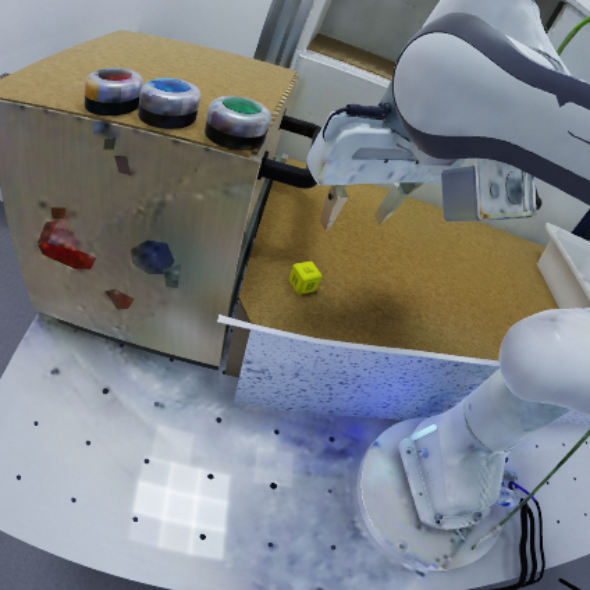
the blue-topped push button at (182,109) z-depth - 14.4 in
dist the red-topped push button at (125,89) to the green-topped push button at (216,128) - 4.8 in
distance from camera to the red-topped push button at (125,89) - 13.9 in
